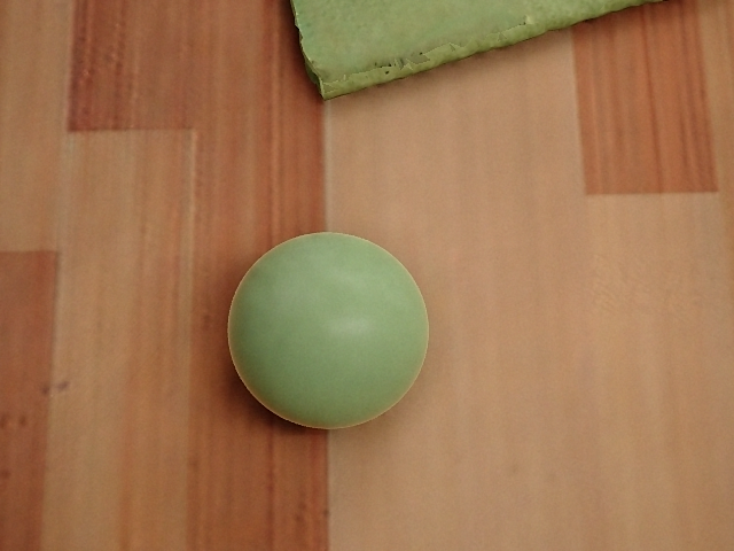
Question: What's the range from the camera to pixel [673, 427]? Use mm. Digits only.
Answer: 424

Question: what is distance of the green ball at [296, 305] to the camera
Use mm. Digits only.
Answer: 393

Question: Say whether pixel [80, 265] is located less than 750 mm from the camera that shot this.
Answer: Yes

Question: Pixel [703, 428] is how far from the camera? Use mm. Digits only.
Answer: 423

